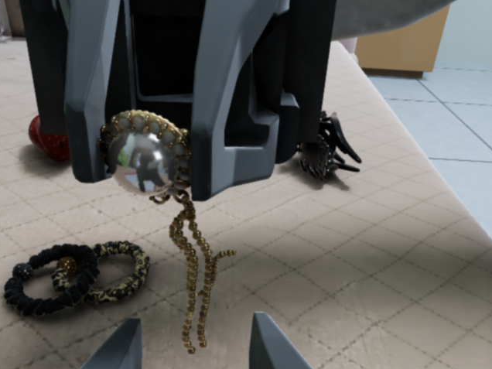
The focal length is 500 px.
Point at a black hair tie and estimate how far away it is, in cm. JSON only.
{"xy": [70, 251], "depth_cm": 32.0}
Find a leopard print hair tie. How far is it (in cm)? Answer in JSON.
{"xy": [137, 282], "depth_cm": 31.3}
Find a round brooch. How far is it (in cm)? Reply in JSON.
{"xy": [148, 150], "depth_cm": 8.6}
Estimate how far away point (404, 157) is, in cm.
52.0
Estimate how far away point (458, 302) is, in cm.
31.5
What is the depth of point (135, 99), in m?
0.155
